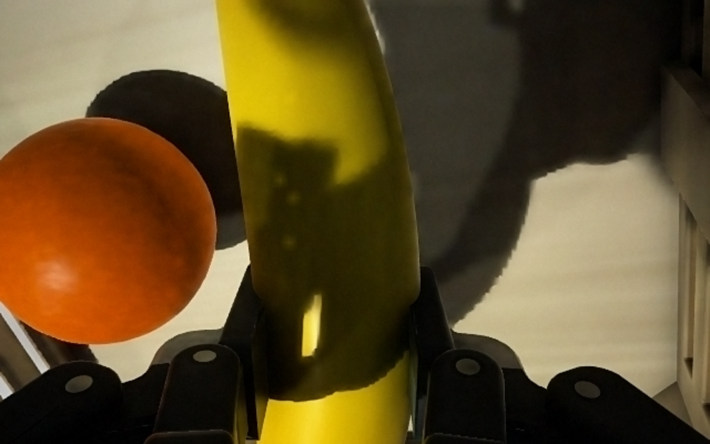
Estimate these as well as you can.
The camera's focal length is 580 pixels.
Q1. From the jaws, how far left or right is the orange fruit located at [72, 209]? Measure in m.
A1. It comes to 0.072 meters to the left.

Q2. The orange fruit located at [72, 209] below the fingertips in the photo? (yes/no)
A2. No.

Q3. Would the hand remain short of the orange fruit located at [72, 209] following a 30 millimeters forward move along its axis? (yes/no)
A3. No.

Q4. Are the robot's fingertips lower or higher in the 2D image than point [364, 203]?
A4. In the 2D image, the robot's fingertips appear lower than point [364, 203].

